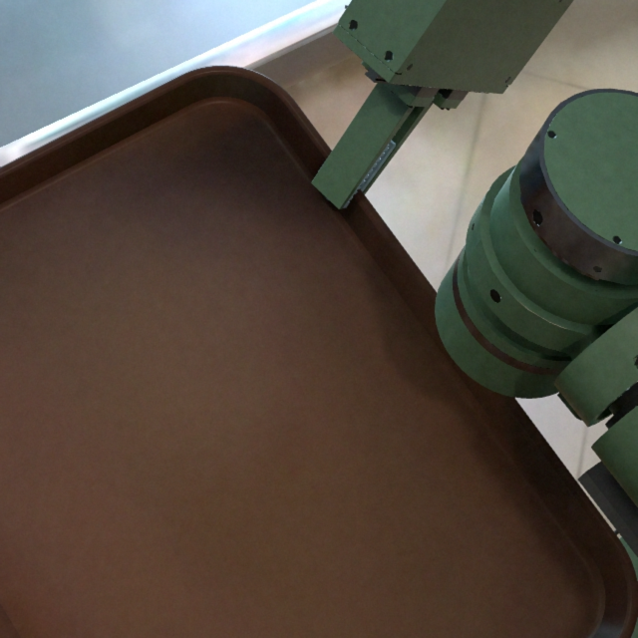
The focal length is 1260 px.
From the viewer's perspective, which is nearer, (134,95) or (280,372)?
(280,372)

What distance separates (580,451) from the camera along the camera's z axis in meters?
1.454

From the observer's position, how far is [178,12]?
4.961 ft

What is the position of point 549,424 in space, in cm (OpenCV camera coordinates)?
(26.8, 12.2, 146.3)

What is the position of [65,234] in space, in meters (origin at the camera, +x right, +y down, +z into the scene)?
(-0.143, -0.048, 0.712)

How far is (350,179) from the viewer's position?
719 mm

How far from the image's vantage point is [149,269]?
0.711 m

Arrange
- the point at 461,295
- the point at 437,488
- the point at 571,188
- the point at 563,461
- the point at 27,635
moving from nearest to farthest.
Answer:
the point at 571,188, the point at 461,295, the point at 27,635, the point at 437,488, the point at 563,461

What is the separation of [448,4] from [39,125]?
0.907 meters

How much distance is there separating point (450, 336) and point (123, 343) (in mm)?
190

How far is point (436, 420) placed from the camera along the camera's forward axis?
2.301 ft

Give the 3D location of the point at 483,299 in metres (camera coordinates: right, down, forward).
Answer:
(0.074, -0.009, 0.565)

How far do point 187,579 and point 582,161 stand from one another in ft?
0.983

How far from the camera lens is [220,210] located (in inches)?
28.72

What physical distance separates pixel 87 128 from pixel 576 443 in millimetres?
890

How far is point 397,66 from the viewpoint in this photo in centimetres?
62.4

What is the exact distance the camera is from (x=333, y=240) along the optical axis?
0.732 m

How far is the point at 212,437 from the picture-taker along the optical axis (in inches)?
26.84

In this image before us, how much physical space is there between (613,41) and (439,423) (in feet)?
3.695

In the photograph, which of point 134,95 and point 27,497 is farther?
point 134,95

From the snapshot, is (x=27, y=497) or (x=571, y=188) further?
(x=27, y=497)

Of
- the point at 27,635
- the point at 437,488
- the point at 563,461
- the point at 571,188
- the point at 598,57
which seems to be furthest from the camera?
the point at 598,57

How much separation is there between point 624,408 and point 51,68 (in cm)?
107.7
